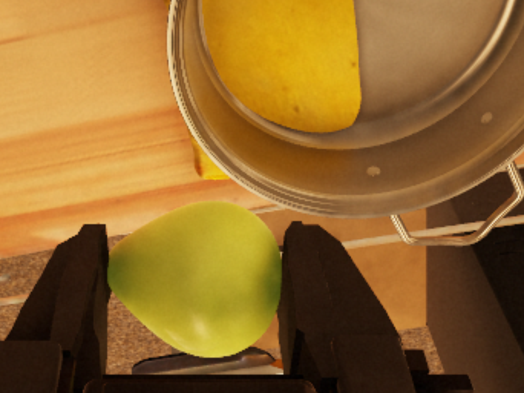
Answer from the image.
If the gripper were to line up with the silver metal pot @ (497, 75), would it shift left or right?
A) right
B) left
-> A)
How much distance separates the camera from the silver metal pot?
A) 18.7 cm
B) 9.3 cm
C) 4.6 cm
-> A)
